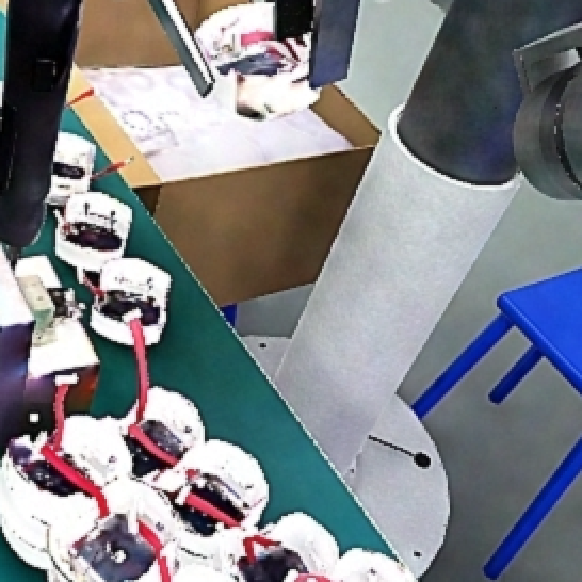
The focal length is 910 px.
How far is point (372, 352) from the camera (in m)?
1.117
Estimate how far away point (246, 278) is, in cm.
144.3
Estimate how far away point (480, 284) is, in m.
2.273
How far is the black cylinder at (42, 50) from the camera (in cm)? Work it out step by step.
Physical size ≈ 4.0 cm
Endpoints: (4, 46), (74, 54)
Size in pixels = √((74 - 4)² + (54 - 46)²) = 70 px
Depth = focal length · physical size / size in pixels = 910 · 4.0 / 70 = 52.0 cm
